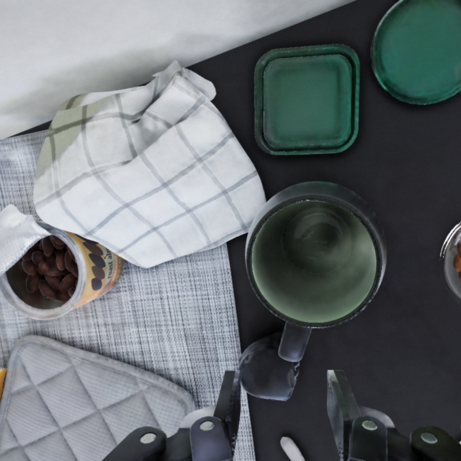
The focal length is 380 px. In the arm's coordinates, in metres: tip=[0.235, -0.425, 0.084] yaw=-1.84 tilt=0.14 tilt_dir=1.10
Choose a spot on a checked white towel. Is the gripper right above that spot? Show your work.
Checked white towel: at (118, 148)
Going straight down, the gripper lands at: (297, 324)
Gap right in the picture ≈ -0.145 m
Gap up in the picture ≈ 0.125 m
Picture right, in the arm's axes = (cos(yaw), sin(yaw)) = (cos(-1.84), sin(-1.84)) = (-0.266, -0.964)
Picture up, in the arm's axes = (-sin(yaw), cos(yaw)) = (0.964, -0.266)
Move = gap right * picture right + gap up * picture up = -0.145 * (-0.266, -0.964) + 0.125 * (0.964, -0.266) = (0.159, 0.107) m
Target = tip + move = (0.235, -0.425) + (0.159, 0.107) = (0.394, -0.318) m
Distance to move = sqrt(0.159^2 + 0.107^2) = 0.192 m
Lined up (within 0.02 m)? 0.192 >= 0.02, so no
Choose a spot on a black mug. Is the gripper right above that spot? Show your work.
Black mug: at (310, 265)
Going straight down, the gripper lands at: (297, 324)
Gap right in the picture ≈ 0.006 m
Gap up in the picture ≈ 0.021 m
Picture right, in the arm's axes = (cos(yaw), sin(yaw)) = (cos(-1.84), sin(-1.84)) = (-0.266, -0.964)
Picture up, in the arm's axes = (-sin(yaw), cos(yaw)) = (0.964, -0.266)
Move = gap right * picture right + gap up * picture up = 0.006 * (-0.266, -0.964) + 0.021 * (0.964, -0.266) = (0.019, -0.011) m
Target = tip + move = (0.235, -0.425) + (0.019, -0.011) = (0.254, -0.436) m
Distance to move = sqrt(0.019^2 + (-0.011)^2) = 0.022 m
Lined up (within 0.02 m)? 0.022 >= 0.02, so no
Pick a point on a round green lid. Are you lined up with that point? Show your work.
Round green lid: at (434, 33)
Going straight down, the gripper lands at: (297, 324)
Gap right in the picture ≈ 0.105 m
Gap up in the picture ≈ 0.220 m
Picture right, in the arm's axes = (cos(yaw), sin(yaw)) = (cos(-1.84), sin(-1.84)) = (-0.266, -0.964)
Picture up, in the arm's axes = (-sin(yaw), cos(yaw)) = (0.964, -0.266)
Move = gap right * picture right + gap up * picture up = 0.105 * (-0.266, -0.964) + 0.220 * (0.964, -0.266) = (0.184, -0.160) m
Target = tip + move = (0.235, -0.425) + (0.184, -0.160) = (0.419, -0.585) m
Distance to move = sqrt(0.184^2 + (-0.160)^2) = 0.244 m
Lined up (within 0.02 m)? 0.244 >= 0.02, so no
